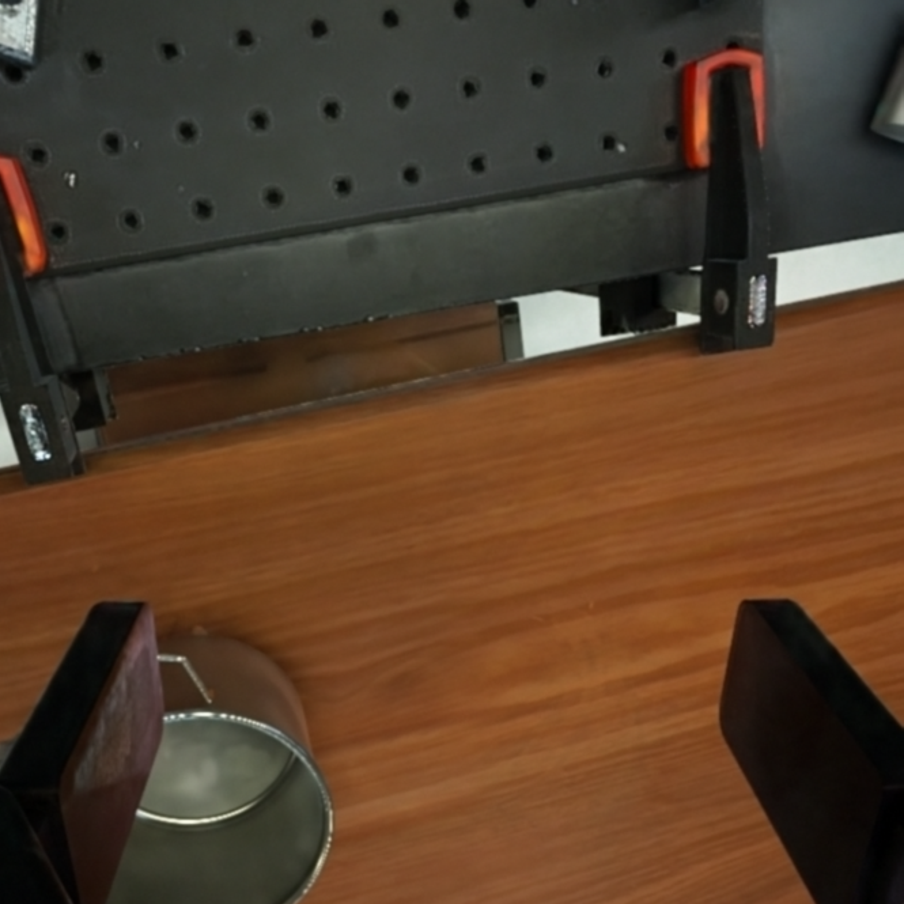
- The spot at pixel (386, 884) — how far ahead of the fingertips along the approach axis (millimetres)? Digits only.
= 193
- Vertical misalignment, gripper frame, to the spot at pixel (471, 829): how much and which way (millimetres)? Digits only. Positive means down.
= 240
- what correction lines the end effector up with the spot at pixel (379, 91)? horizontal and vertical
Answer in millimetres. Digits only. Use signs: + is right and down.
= (-8, -71)
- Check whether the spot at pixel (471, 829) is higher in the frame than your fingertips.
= no
